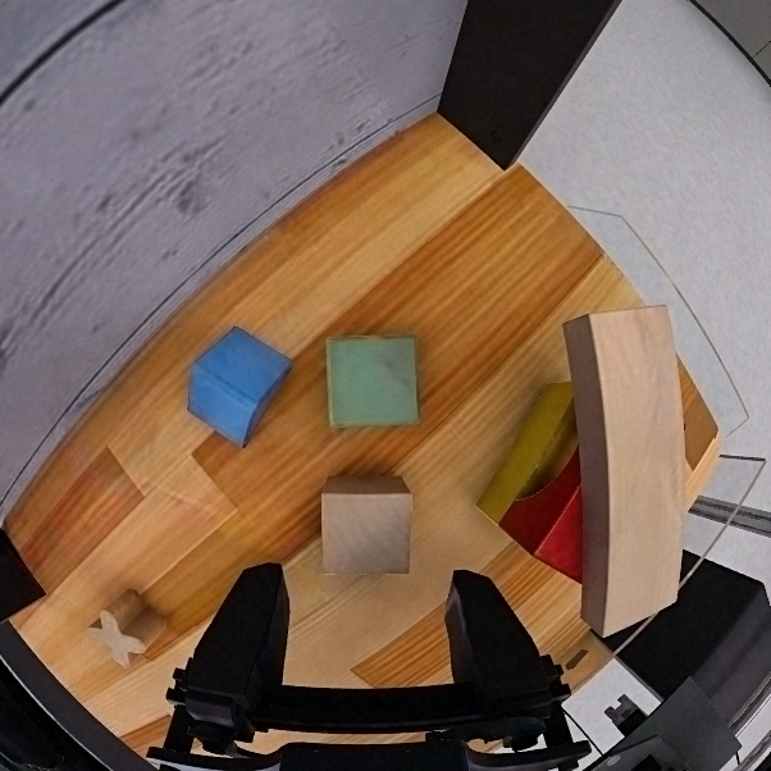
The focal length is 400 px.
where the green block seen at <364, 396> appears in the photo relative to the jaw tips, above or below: above
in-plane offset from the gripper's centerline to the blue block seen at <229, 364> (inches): 2.0 to the left, 2.3 up
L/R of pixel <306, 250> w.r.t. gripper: left
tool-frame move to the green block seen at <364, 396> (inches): 0.1 to the left, 2.1 up, 1.3 forward
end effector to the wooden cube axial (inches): 0.7
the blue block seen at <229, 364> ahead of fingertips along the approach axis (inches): 2.0
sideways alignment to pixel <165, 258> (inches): 2.7 to the left
